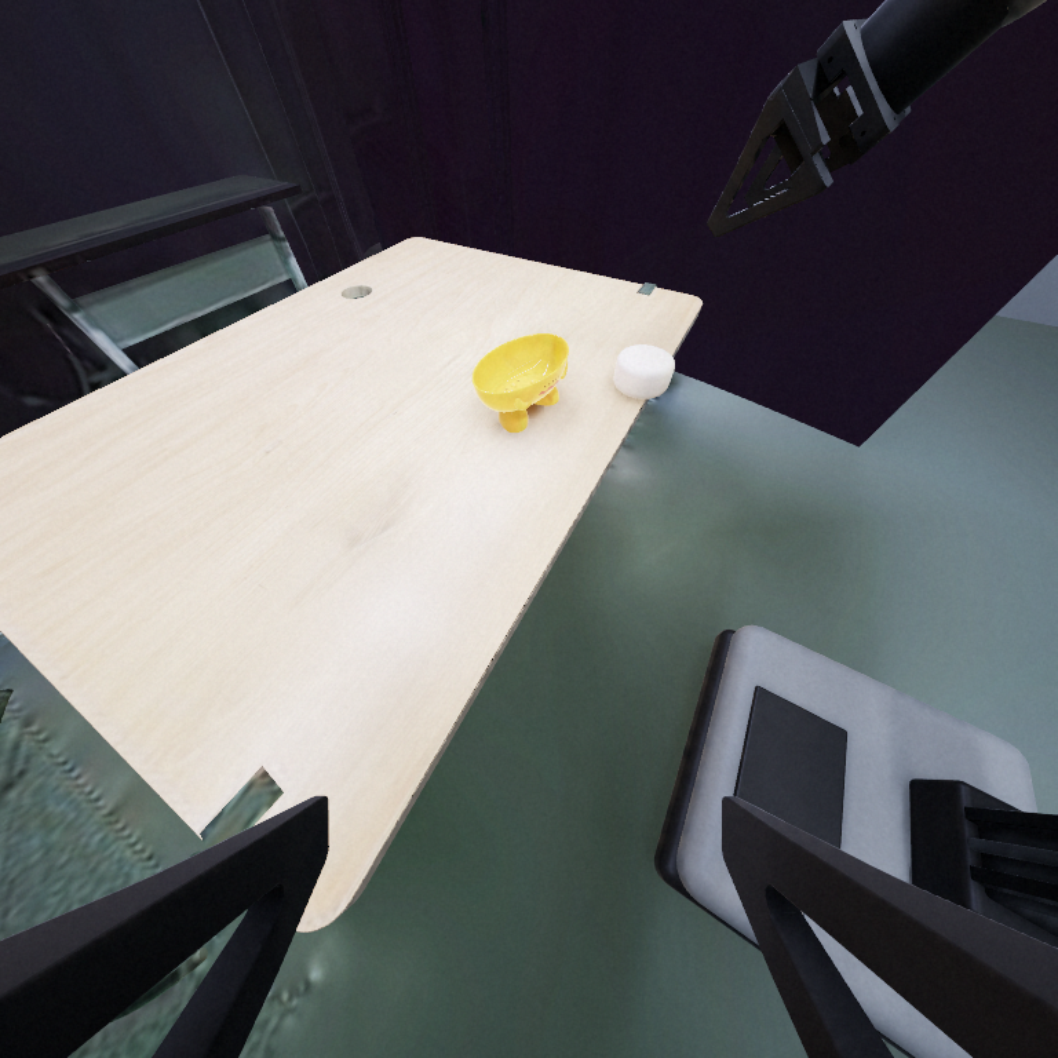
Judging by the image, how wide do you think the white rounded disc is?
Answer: Just about 6.3 cm.
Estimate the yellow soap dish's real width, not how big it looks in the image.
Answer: 8.4 cm wide.
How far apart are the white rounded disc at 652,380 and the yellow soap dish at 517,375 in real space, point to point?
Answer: Straight line: 15.2 cm.
